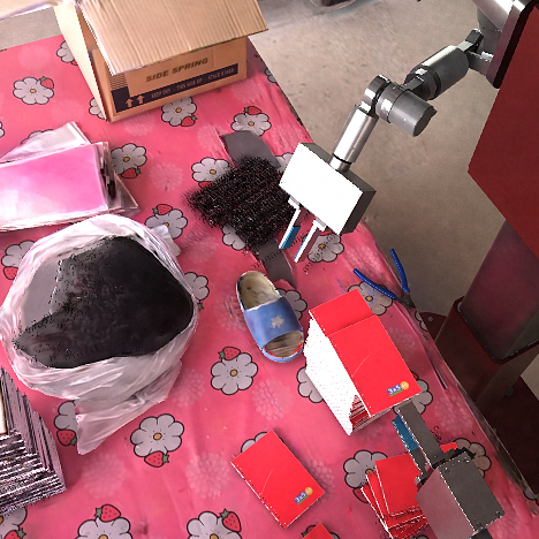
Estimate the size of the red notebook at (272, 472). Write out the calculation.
True size ≈ 13.0 cm
Opposite edges: (250, 445), (305, 511)
Size in pixels = √((305 − 250)² + (511 − 445)²) = 86 px
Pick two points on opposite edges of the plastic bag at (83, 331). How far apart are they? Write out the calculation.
True size ≈ 30.0 cm
Opposite edges: (18, 377), (179, 266)
Size in pixels = √((179 − 18)² + (377 − 266)²) = 196 px
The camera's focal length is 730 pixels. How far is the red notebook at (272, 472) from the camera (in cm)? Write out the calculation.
Distance = focal length × true size / size in pixels = 730 × 13.0 / 86 = 110.3 cm
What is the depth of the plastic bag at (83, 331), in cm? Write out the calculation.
Distance = focal length × true size / size in pixels = 730 × 30.0 / 196 = 111.7 cm
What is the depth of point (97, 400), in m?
1.09
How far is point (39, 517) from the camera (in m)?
1.05
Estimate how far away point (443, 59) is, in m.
1.16
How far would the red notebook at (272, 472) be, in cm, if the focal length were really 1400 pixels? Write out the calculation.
Distance = focal length × true size / size in pixels = 1400 × 13.0 / 86 = 211.6 cm
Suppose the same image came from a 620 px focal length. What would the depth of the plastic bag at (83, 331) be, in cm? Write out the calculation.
Distance = focal length × true size / size in pixels = 620 × 30.0 / 196 = 94.9 cm
